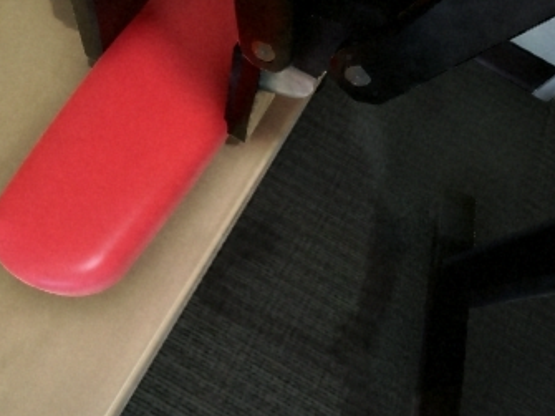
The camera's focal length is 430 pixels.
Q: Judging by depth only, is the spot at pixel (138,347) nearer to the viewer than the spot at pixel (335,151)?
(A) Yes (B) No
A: A
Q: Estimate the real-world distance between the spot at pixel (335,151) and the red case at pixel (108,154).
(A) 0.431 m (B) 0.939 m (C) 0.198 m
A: B
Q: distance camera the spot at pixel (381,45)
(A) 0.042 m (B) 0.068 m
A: B
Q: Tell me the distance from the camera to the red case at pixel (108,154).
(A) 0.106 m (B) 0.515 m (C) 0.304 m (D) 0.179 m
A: A
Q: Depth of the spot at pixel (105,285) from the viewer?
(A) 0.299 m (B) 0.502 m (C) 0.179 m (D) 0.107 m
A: D
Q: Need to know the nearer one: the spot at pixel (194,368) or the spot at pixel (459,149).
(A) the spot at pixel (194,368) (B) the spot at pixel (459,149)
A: A
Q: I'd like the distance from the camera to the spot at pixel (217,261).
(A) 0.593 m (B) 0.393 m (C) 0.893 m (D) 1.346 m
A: C
